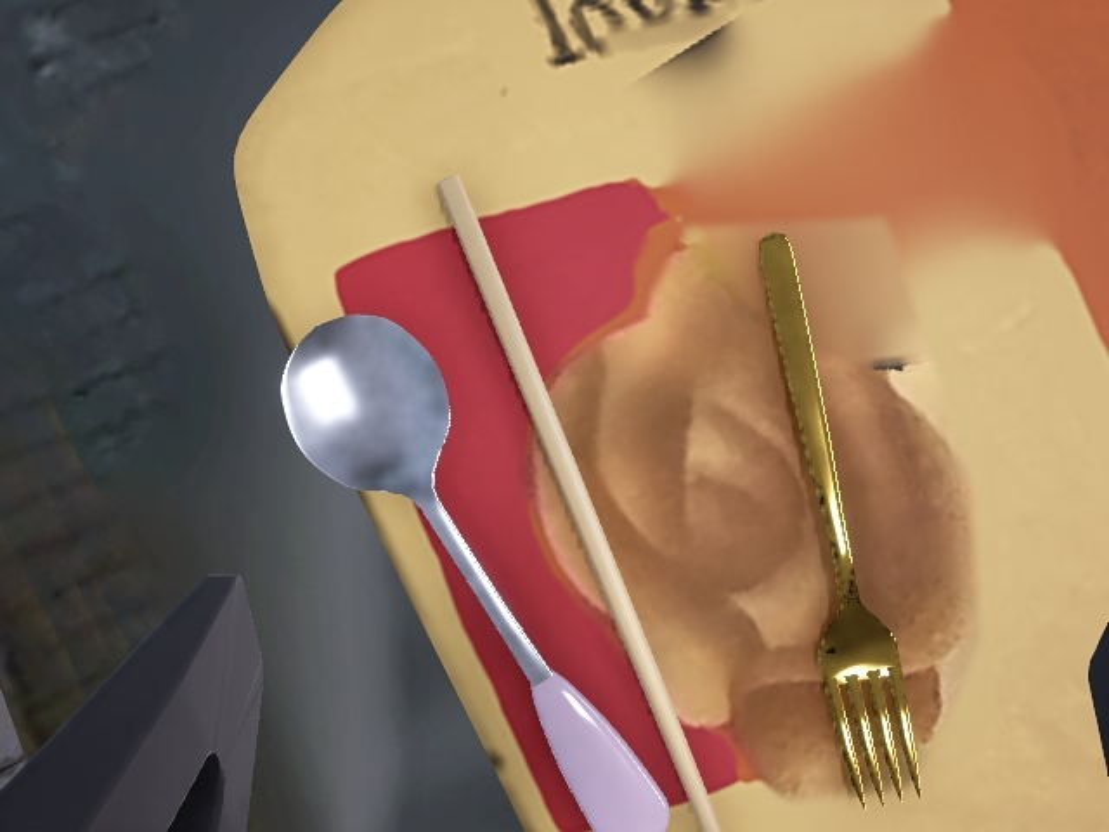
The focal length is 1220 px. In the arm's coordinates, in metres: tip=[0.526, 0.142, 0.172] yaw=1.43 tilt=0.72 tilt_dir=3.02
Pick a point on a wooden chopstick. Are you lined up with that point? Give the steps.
Wooden chopstick: pixel (451, 196)
Where the gripper would land, going straight down: (614, 489)
Offset right in the image ≈ -0.042 m
Offset up in the image ≈ 0.077 m
Image right, in the arm's axes = (cos(yaw), sin(yaw)) = (cos(1.43), sin(1.43)) = (0.140, 0.990)
Image up, in the arm's axes = (-sin(yaw), cos(yaw)) = (-0.990, 0.140)
Move = offset right × image right + offset up × image up = -0.042 × (0.140, 0.990) + 0.077 × (-0.990, 0.140) = (-0.082, -0.031) m
Goal = tip + move = (0.526, 0.142) + (-0.082, -0.031) = (0.444, 0.111) m
Length of the move = √((-0.082)² + (-0.031)²) = 0.088 m
Lined up (within 0.02 m)? 0.088 ≥ 0.02, so no
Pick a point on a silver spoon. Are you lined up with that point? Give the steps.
Silver spoon: pixel (364, 387)
Where the gripper would land, going straight down: (614, 489)
Offset right in the image ≈ -0.067 m
Offset up in the image ≈ 0.028 m
Image right, in the arm's axes = (cos(yaw), sin(yaw)) = (cos(1.43), sin(1.43)) = (0.140, 0.990)
Image up, in the arm's axes = (-sin(yaw), cos(yaw)) = (-0.990, 0.140)
Move = offset right × image right + offset up × image up = -0.067 × (0.140, 0.990) + 0.028 × (-0.990, 0.140) = (-0.037, -0.062) m
Goal = tip + move = (0.526, 0.142) + (-0.037, -0.062) = (0.489, 0.080) m
Length of the move = √((-0.037)² + (-0.062)²) = 0.072 m
Lined up (within 0.02 m)? 0.072 ≥ 0.02, so no
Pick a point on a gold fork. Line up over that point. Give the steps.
Gold fork: pixel (853, 649)
Where the gripper would land, going straight down: (614, 489)
Offset right in the image ≈ 0.061 m
Offset up in the image ≈ -0.042 m
Image right, in the arm's axes = (cos(yaw), sin(yaw)) = (cos(1.43), sin(1.43)) = (0.140, 0.990)
Image up, in the arm's axes = (-sin(yaw), cos(yaw)) = (-0.990, 0.140)
Move = offset right × image right + offset up × image up = 0.061 × (0.140, 0.990) + (-0.042) × (-0.990, 0.140) = (0.050, 0.055) m
Goal = tip + move = (0.526, 0.142) + (0.050, 0.055) = (0.576, 0.197) m
Length of the move = √(0.050² + 0.055²) = 0.074 m
Lined up before moving (within 0.02 m)? 0.074 ≥ 0.02, so no
